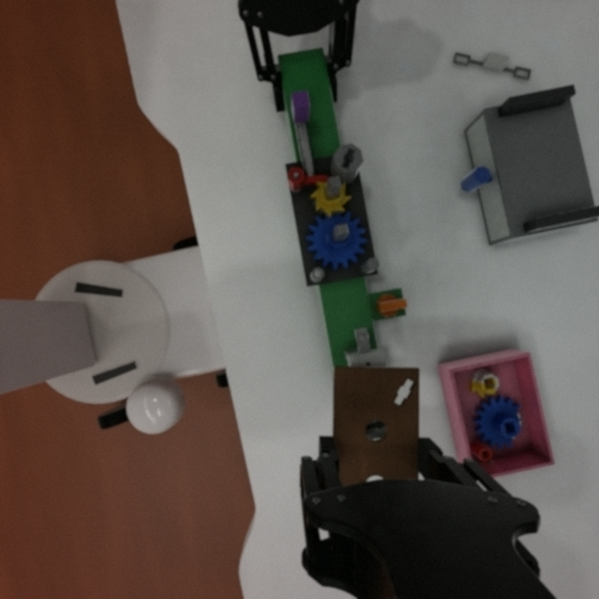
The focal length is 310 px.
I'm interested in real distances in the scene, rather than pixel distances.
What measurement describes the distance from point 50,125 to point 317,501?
1.418 metres

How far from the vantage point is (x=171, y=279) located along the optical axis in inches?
28.33

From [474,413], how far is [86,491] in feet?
4.069

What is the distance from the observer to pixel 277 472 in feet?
0.973

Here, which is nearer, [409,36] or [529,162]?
[529,162]

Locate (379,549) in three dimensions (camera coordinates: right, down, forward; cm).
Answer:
(2.5, 7.8, 9.8)

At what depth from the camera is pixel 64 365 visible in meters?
0.611

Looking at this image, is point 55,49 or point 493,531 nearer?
point 493,531

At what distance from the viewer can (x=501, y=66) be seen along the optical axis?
299 mm

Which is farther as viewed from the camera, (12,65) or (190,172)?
(12,65)

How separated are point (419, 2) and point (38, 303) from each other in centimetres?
73.1

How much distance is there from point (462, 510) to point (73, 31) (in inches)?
62.71

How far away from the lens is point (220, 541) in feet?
3.346

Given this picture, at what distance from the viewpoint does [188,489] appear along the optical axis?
102.3 centimetres

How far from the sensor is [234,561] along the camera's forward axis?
3.343 feet

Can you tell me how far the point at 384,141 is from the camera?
0.305 meters

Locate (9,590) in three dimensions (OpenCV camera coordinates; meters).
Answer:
(-0.940, 0.942, 1.011)
